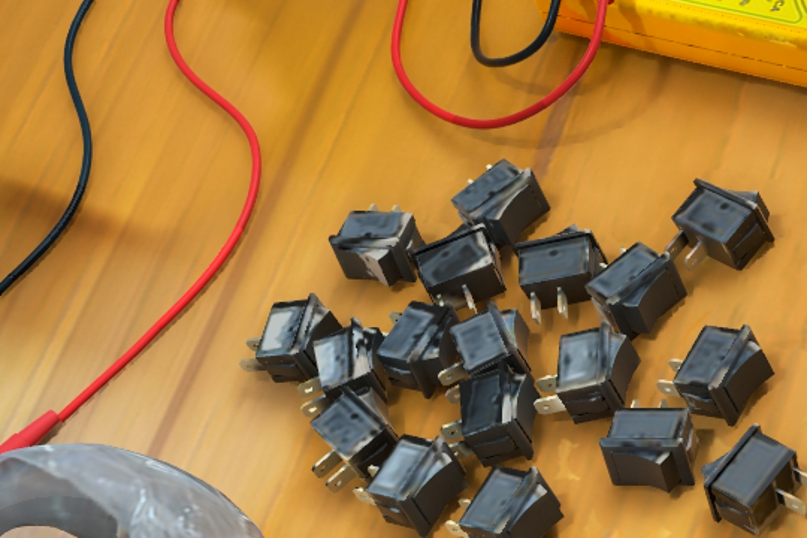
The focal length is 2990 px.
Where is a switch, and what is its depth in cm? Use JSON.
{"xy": [622, 302], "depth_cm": 74.5}
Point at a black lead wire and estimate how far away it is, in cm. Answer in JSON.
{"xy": [60, 227], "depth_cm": 84.4}
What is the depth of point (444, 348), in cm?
75.6
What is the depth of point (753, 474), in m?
0.695
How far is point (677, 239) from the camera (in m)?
0.761
